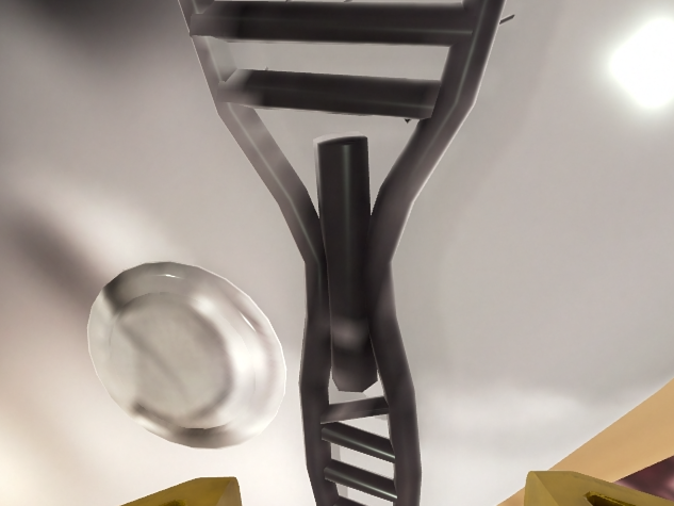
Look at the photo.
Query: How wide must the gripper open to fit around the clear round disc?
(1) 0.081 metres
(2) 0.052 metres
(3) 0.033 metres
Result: 2
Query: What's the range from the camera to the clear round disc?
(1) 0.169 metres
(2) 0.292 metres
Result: 1
